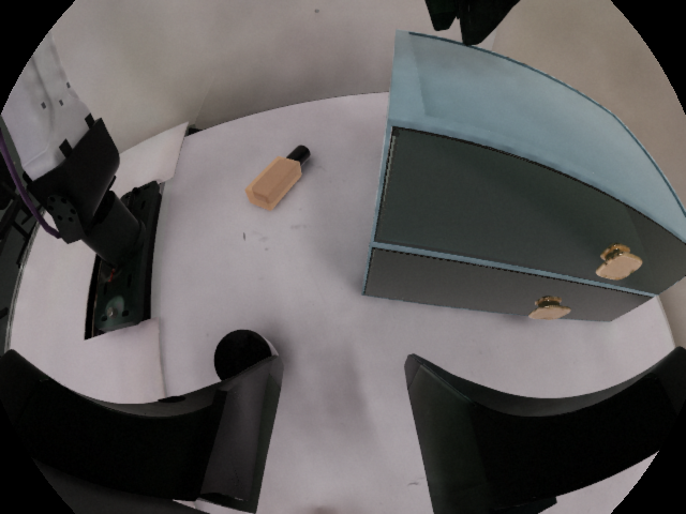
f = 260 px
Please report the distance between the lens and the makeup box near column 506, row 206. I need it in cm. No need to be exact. roughly 10 cm
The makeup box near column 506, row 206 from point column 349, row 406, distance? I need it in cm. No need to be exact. roughly 17 cm
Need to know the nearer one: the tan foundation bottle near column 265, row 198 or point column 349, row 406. point column 349, row 406
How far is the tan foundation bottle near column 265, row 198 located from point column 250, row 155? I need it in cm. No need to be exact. roughly 12 cm
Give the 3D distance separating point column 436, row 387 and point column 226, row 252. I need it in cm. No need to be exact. roughly 23 cm
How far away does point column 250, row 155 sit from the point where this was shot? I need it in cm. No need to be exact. roughly 32 cm
